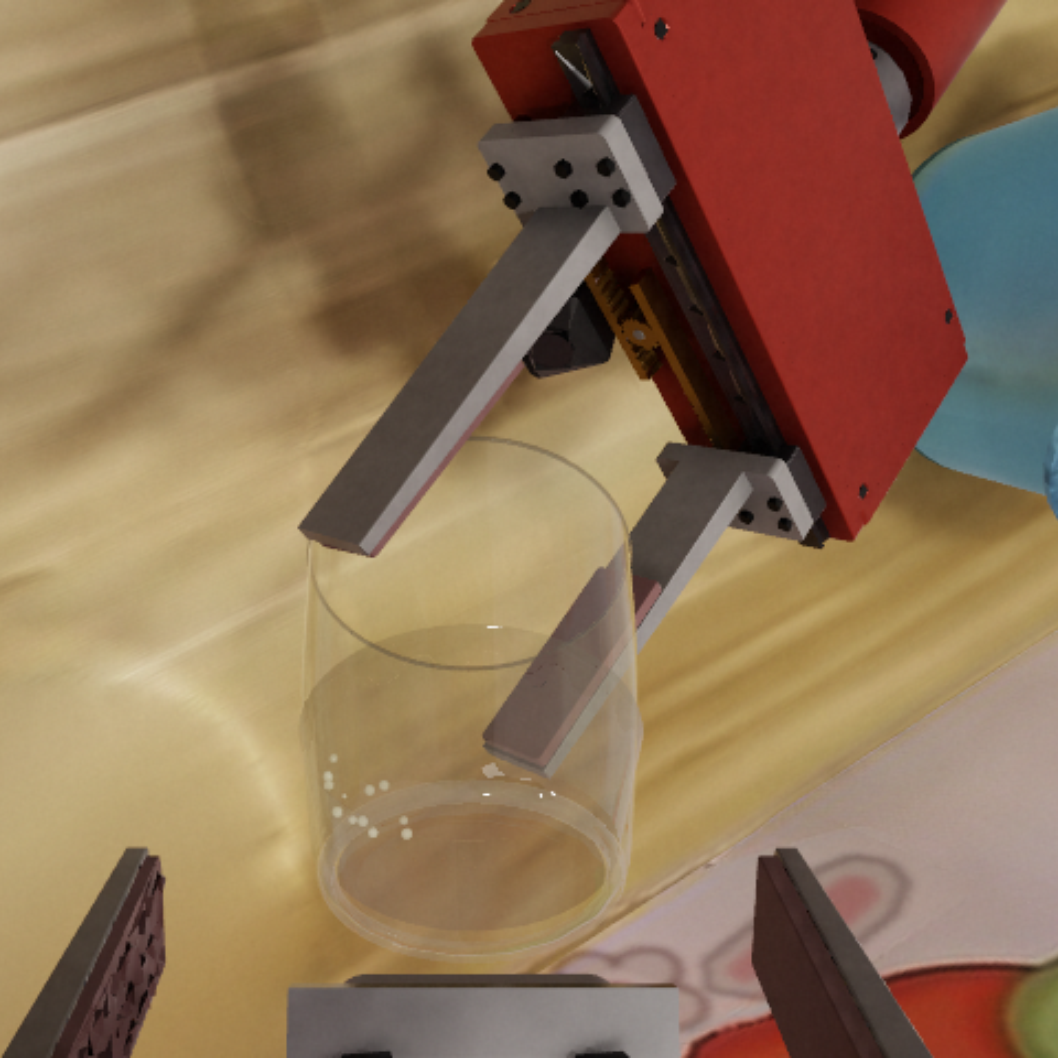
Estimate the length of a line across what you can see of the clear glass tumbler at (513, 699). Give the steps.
Physical size ≈ 6.4 cm
Opposite edges: (302, 699), (637, 699)
Apparent size = 637 - 302 = 335 px
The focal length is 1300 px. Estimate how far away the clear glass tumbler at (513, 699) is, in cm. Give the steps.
Distance from the camera = focal length × physical size / apparent size = 1300 × 6.4 / 335 = 24.8 cm
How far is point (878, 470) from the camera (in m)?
0.354
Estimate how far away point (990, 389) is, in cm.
48.8
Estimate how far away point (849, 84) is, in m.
0.314
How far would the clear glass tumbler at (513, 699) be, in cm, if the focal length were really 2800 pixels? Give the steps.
Distance from the camera = focal length × physical size / apparent size = 2800 × 6.4 / 335 = 53.5 cm
